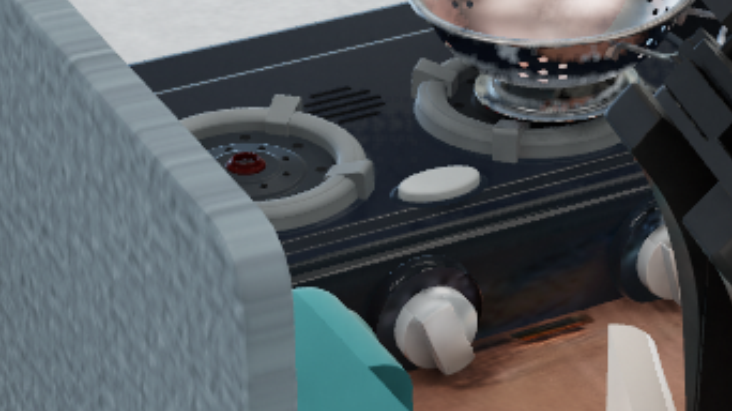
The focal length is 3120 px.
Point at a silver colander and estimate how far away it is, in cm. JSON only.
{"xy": [534, 71], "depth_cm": 103.9}
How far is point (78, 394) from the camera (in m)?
0.565
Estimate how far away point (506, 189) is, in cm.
104.3
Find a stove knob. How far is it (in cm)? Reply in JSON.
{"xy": [448, 322], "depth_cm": 100.8}
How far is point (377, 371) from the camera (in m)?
0.743
